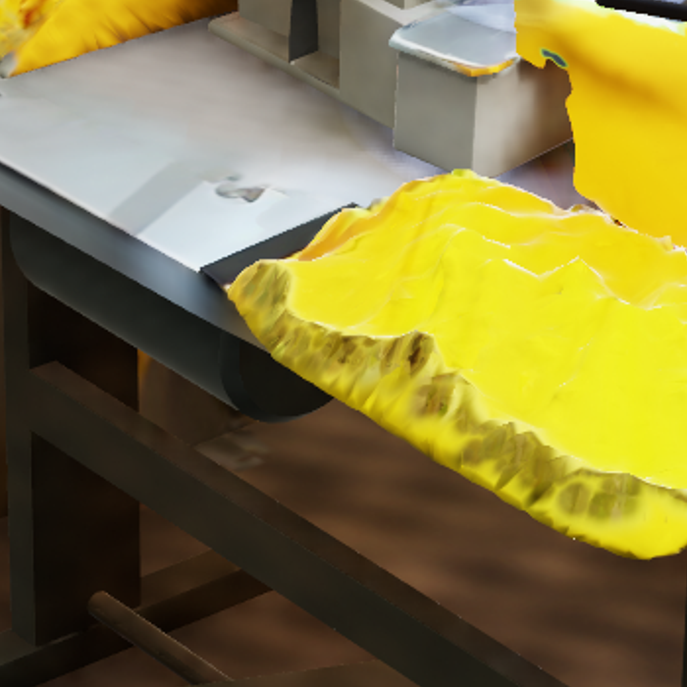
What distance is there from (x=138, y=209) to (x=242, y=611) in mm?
942

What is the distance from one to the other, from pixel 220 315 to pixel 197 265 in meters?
0.041

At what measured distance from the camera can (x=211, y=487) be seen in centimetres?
346.6

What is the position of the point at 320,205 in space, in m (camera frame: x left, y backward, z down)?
(0.016, -3.045, -0.101)

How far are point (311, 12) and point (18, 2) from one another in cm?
22.7

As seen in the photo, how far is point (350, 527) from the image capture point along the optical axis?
13.287 feet

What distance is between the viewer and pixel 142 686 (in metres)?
3.794

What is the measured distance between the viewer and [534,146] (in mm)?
3108

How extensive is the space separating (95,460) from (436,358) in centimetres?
89.7

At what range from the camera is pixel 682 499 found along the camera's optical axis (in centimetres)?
261.8

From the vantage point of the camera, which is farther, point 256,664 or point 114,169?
point 256,664

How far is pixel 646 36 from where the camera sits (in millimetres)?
3112

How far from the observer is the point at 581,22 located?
10.173 feet

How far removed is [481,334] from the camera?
108.82 inches

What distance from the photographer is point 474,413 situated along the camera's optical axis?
2710 mm

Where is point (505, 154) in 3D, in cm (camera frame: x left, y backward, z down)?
(-11.9, -308.2, -14.0)

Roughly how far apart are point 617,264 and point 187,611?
111.5 centimetres

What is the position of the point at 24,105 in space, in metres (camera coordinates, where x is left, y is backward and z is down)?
(0.244, -3.195, -0.182)

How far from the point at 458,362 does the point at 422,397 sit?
42mm
